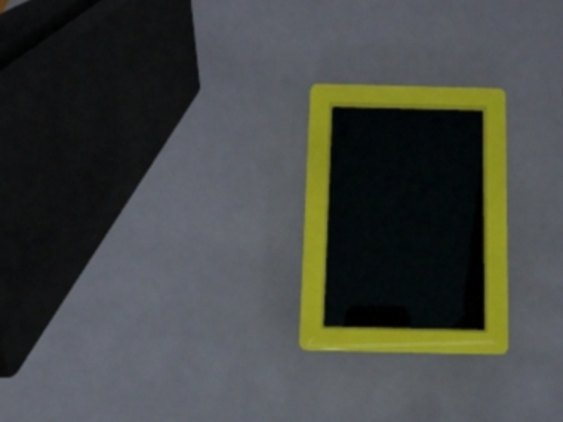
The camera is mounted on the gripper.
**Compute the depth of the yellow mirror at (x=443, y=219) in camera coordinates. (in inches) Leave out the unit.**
5.4

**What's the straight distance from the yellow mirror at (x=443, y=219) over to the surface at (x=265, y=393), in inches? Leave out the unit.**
2.0

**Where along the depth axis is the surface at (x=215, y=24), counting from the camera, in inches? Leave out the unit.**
6.3

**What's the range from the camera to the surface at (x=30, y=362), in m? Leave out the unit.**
0.153

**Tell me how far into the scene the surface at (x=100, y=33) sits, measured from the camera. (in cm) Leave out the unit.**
7.3

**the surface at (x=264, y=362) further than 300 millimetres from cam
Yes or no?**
No.

